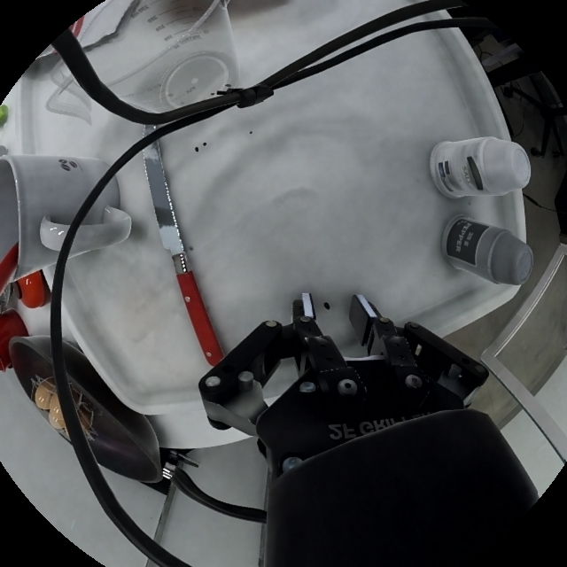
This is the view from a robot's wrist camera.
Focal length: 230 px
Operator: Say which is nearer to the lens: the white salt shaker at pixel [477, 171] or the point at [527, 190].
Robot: the white salt shaker at pixel [477, 171]
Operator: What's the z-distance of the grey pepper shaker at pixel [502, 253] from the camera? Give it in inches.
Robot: 3.7 inches
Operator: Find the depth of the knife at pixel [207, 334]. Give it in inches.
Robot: 6.7 inches
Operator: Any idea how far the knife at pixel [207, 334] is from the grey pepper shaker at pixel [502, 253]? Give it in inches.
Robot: 8.4 inches
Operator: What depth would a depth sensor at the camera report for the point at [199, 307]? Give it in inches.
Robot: 6.5 inches
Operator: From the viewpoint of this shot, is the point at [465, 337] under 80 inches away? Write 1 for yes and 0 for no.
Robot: 1
